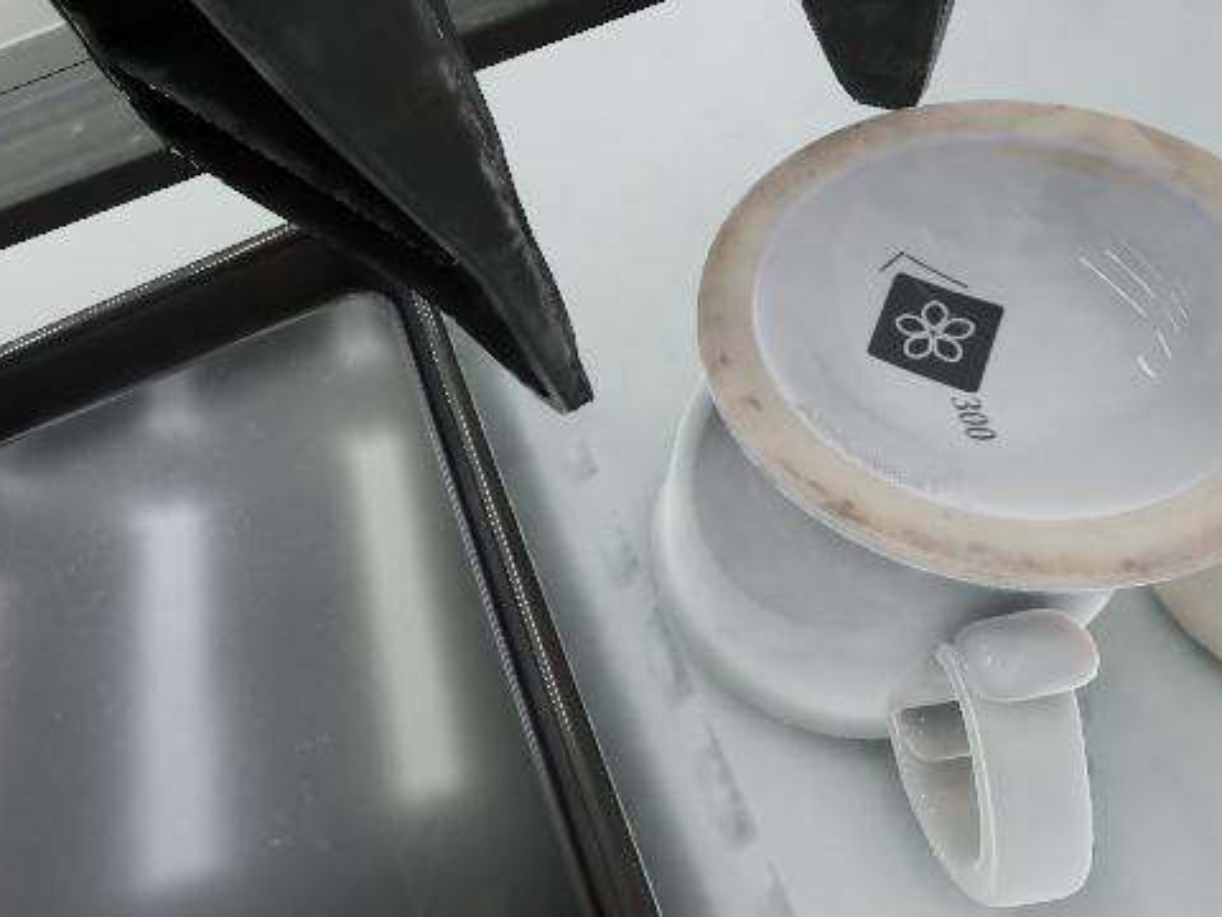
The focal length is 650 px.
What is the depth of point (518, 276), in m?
0.084
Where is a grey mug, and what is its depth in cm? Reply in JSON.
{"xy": [1006, 431], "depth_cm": 7.6}
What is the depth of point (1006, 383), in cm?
8.0
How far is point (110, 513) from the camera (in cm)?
20.5
